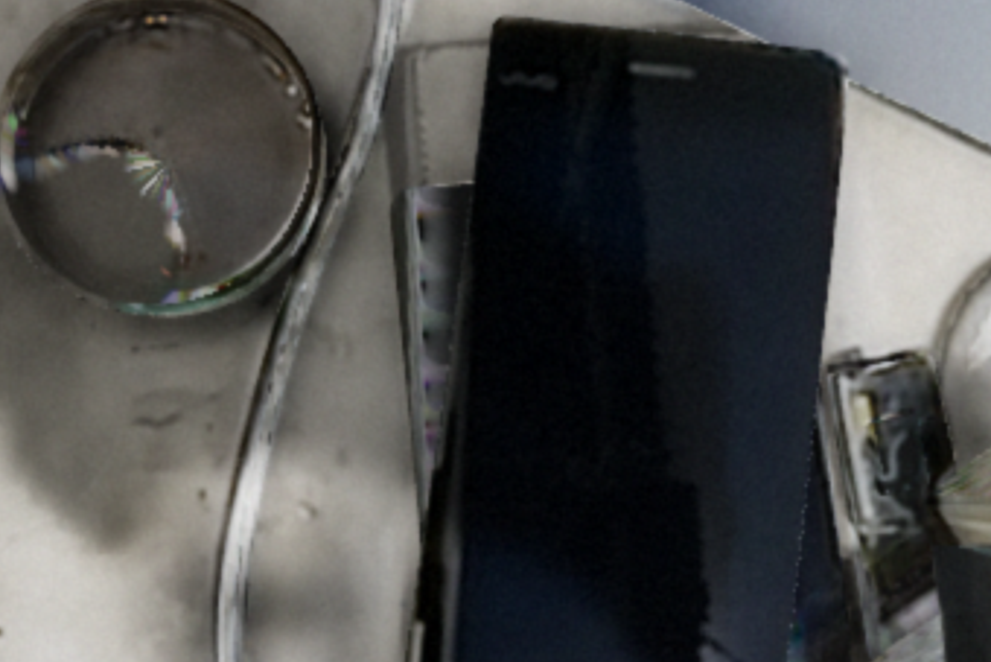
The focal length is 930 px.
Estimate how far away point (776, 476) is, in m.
0.168
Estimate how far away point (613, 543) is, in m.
0.167
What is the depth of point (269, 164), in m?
0.180
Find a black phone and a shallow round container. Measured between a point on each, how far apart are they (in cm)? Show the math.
Black phone: at (596, 465), depth: about 16.8 cm
Shallow round container: at (135, 100), depth: about 18.1 cm
Offset across the image: about 11.3 cm
Depth offset = 18.1 - 16.8 = 1.3 cm
Straight-line distance = sqrt(offset across the image^2 + depth offset^2) = sqrt(11.3^2 + 1.3^2) = 11.4 cm
